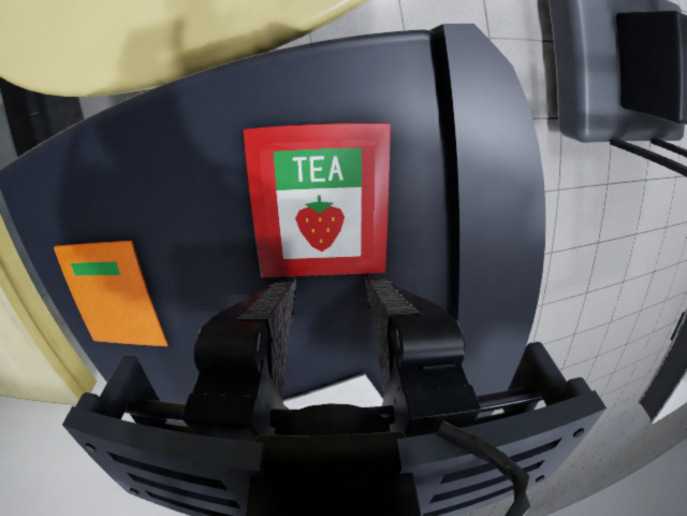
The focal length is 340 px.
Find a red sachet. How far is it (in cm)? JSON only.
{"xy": [342, 220], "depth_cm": 15.7}
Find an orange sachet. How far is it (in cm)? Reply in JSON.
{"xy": [119, 290], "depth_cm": 17.0}
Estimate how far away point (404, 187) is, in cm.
15.7
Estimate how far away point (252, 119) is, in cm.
13.8
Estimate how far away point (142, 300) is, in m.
0.17
